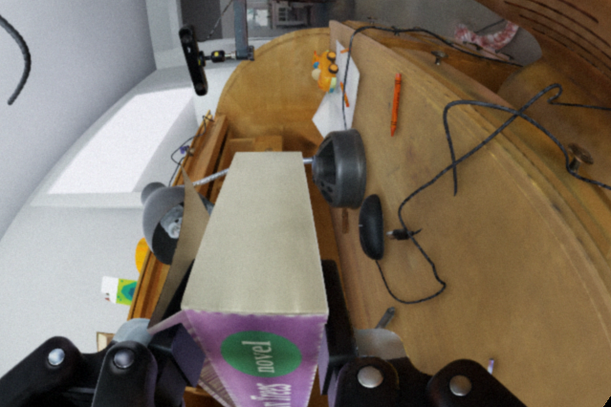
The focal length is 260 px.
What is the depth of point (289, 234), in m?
0.08
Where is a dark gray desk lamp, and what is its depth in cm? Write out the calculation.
Pixel: (346, 176)
Opposite edges: (334, 131), (334, 208)
Size in pixels = 208 - 131 = 77 px
Real size ≈ 15.4 cm
Distance from the camera = focal length * real size / size in pixels = 260 * 15.4 / 77 = 52.0 cm
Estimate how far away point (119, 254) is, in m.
0.82
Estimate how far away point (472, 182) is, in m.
0.18
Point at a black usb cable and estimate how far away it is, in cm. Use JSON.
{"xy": [398, 236], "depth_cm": 30.5}
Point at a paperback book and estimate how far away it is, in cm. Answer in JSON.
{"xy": [267, 263], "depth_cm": 6.6}
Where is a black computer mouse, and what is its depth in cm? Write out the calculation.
Pixel: (370, 215)
Opposite edges: (371, 194), (371, 258)
Size in pixels = 258 - 194 = 64 px
Real size ≈ 10.2 cm
Distance from the camera = focal length * real size / size in pixels = 260 * 10.2 / 64 = 41.4 cm
